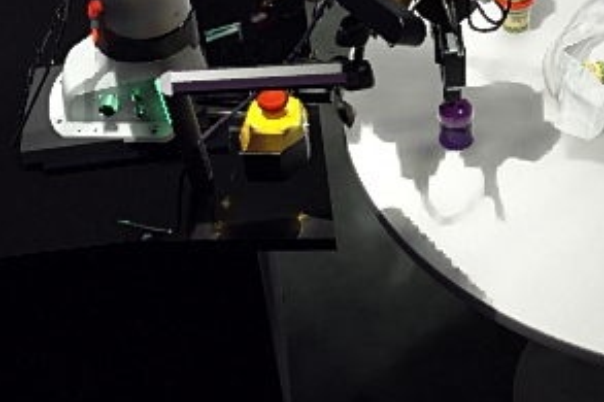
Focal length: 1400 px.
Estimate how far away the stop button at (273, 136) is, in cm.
174.5
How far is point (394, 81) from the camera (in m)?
1.95
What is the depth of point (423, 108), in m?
1.90
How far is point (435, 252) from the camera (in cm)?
171.0
